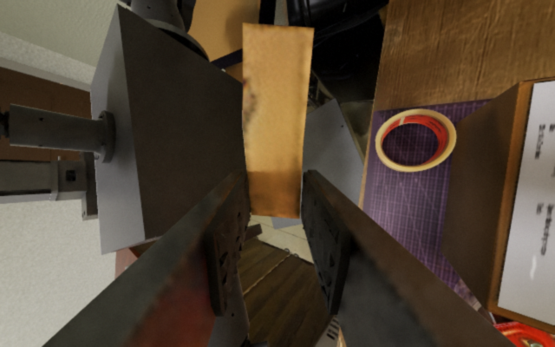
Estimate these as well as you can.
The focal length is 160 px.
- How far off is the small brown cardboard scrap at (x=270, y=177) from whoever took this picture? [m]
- 0.071 m
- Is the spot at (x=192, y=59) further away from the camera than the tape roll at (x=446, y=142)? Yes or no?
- yes
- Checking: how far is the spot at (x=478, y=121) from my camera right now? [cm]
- 19.1 cm
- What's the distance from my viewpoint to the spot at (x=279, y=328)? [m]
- 0.668 m
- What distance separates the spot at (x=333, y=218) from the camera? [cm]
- 3.7 cm
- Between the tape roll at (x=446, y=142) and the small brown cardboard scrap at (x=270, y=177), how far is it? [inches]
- 11.3 in
